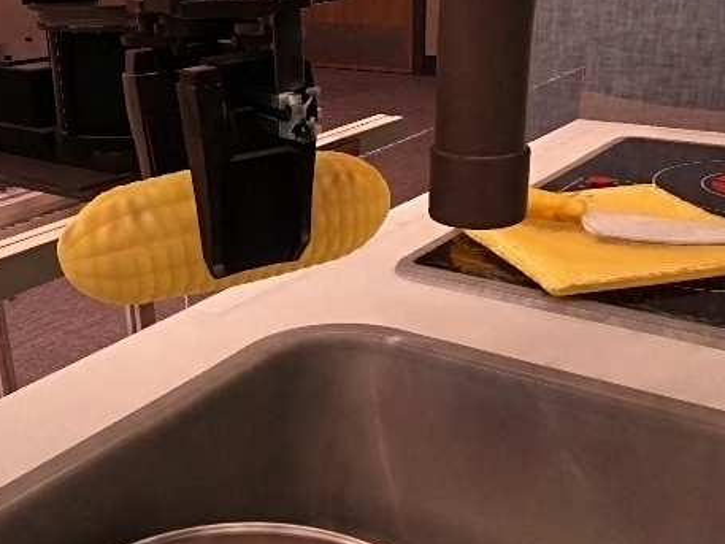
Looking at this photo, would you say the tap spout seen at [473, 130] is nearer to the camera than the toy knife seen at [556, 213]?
yep
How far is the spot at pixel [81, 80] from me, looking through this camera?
517 mm
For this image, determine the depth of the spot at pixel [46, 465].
246 mm
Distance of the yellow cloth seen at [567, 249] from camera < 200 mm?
nope
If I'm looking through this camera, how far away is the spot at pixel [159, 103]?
248 mm
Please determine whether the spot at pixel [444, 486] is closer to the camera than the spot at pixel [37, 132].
yep
